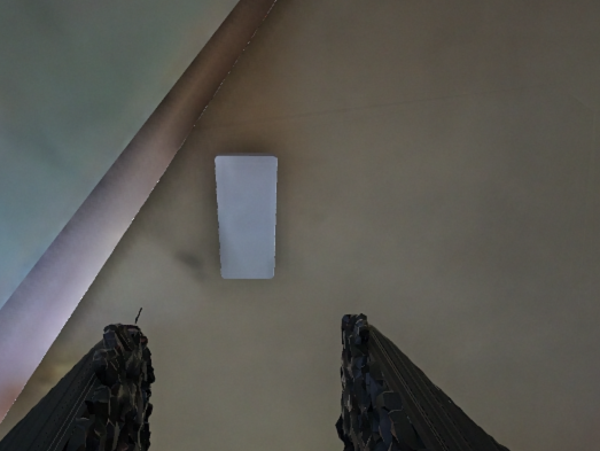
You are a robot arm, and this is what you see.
Question: Camera distance of the small pale rectangle seen at (244,227)?
Answer: 13.9 cm

Question: Camera distance of the spot at (356,317)?
Answer: 9.0 cm

Question: Camera distance of the spot at (38,220)?
Answer: 12.4 cm

Question: Camera distance of the spot at (406,387)?
Answer: 7.5 cm

Question: Camera distance of the spot at (28,108)?
Answer: 11.1 cm

Question: Camera distance of the spot at (164,106)?
Answer: 12.1 cm

Question: I want to know how far the spot at (25,191) is from the camera.
Answer: 12.0 cm

